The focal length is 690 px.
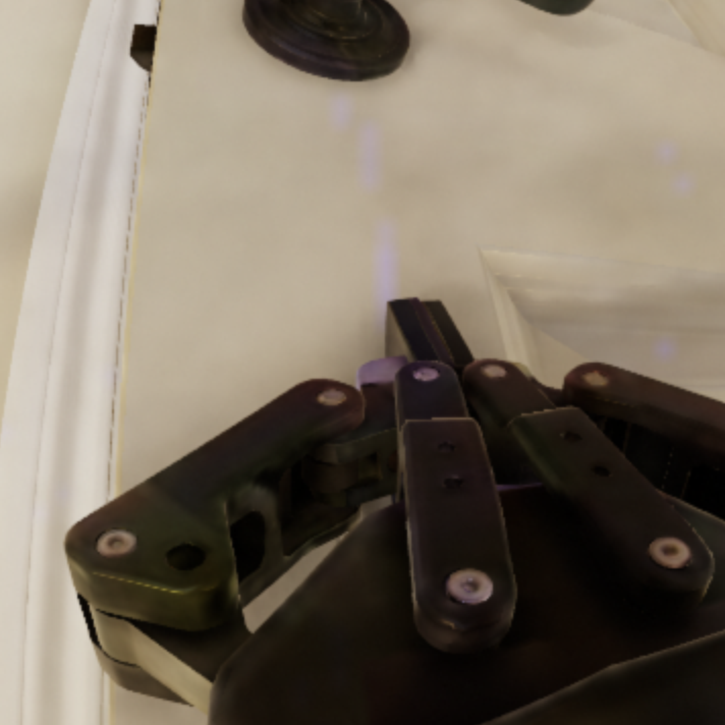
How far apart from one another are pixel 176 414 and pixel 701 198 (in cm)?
23.2

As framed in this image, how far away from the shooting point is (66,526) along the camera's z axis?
0.908 feet

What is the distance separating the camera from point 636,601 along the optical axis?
2.99 inches

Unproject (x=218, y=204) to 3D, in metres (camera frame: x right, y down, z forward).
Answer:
(-0.039, -0.043, 0.183)

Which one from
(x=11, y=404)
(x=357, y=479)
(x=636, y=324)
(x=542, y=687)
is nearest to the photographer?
(x=542, y=687)

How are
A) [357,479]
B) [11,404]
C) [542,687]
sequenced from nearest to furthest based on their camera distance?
1. [542,687]
2. [357,479]
3. [11,404]

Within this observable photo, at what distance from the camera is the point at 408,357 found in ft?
0.475

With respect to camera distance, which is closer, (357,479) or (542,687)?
(542,687)

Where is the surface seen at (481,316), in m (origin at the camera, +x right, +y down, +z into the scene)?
(0.034, -0.012, 0.194)

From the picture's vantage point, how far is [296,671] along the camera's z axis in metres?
0.071

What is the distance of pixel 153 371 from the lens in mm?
155

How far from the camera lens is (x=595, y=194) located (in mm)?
239

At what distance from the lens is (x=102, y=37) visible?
16.52 inches

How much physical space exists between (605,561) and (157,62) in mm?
199

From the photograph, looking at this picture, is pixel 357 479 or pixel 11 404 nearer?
pixel 357 479

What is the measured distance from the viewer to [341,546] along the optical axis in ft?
0.300

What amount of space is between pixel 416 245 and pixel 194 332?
0.236ft

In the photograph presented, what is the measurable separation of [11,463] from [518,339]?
0.728 feet

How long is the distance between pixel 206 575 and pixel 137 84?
0.406 meters

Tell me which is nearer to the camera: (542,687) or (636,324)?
(542,687)

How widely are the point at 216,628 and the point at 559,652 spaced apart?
4.2 centimetres

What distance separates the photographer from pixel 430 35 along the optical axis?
0.258 m

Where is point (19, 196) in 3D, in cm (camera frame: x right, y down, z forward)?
(-20.3, -9.6, 36.5)
